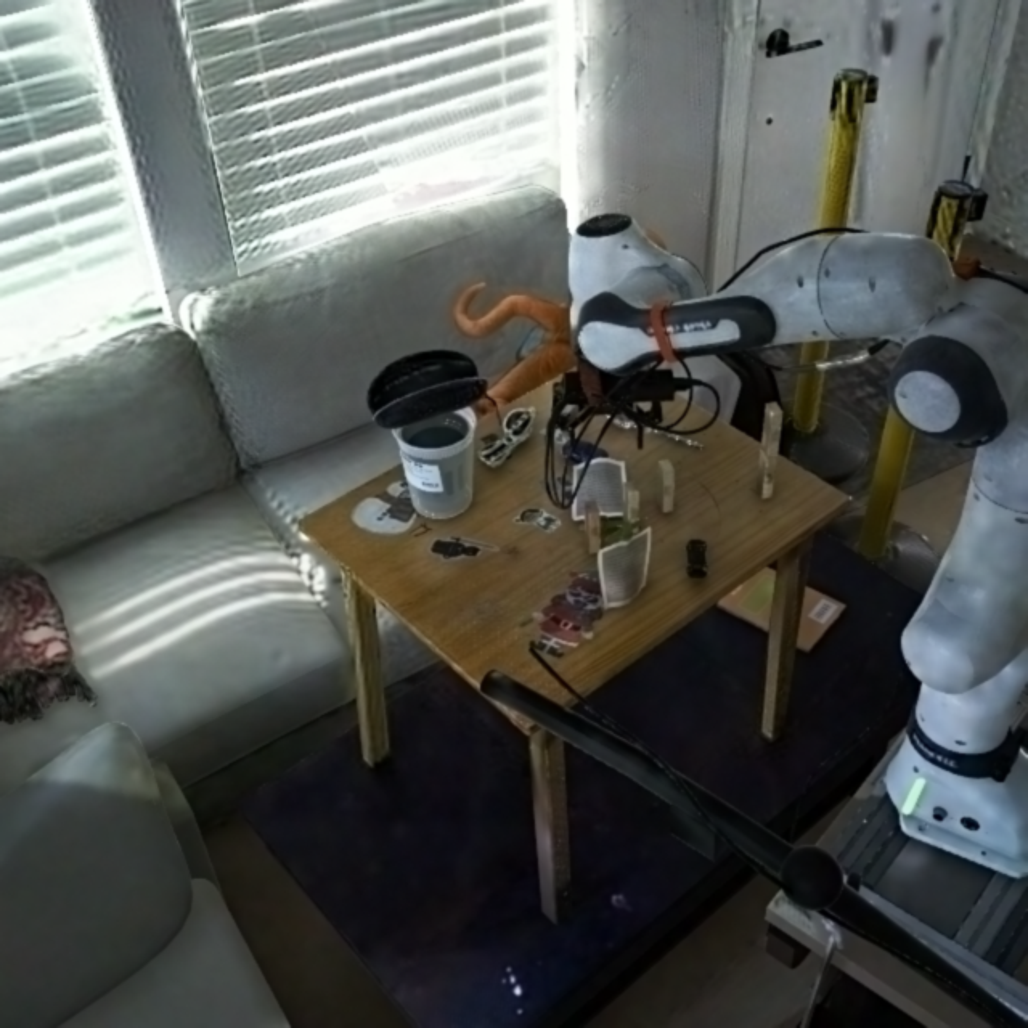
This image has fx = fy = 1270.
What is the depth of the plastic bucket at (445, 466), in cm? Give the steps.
Actual span ≈ 9.6 cm
Edge pixels: (406, 476), (473, 458)
Apparent span = √((473 - 406)² + (476 - 458)²) = 69 px
Depth = focal length × actual span / apparent span = 1270 × 9.6 / 69 = 176.7 cm
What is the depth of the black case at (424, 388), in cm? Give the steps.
Actual span ≈ 16.6 cm
Edge pixels: (366, 390), (488, 387)
Apparent span = √((488 - 366)² + (390 - 387)²) = 122 px
Depth = focal length × actual span / apparent span = 1270 × 16.6 / 122 = 172.8 cm
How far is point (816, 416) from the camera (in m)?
3.259
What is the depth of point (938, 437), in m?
1.247
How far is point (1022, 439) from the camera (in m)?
1.246
